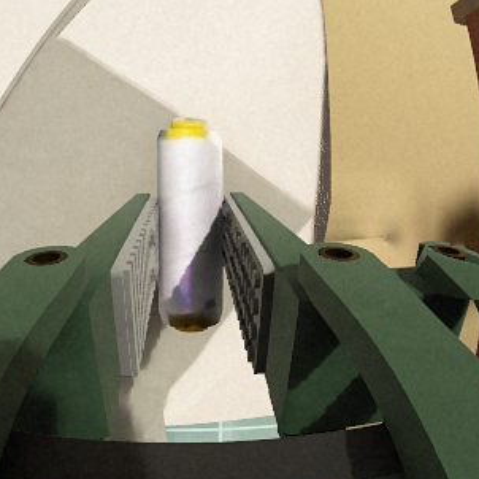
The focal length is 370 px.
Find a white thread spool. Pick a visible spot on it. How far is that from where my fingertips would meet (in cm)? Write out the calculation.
Where the fingertips would meet: pixel (190, 229), depth ≈ 12.4 cm
White thread spool: pixel (176, 164), depth ≈ 11.2 cm
Forward = object depth - fingertip depth = 11.2 - 12.4 = -1.2 cm
Right of the fingertips ≈ -0.4 cm
Down from the fingertips ≈ -2.0 cm
Total distance = √(forward² + right² + down²) = √((-1.2)² + (-0.4)² + (-2.0)²) = 2.4 cm
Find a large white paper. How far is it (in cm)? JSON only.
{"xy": [265, 54], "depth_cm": 17.0}
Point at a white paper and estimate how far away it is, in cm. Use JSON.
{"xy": [130, 21], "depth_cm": 16.8}
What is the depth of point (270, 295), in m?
0.060
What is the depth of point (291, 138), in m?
0.173
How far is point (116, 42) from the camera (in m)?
0.169
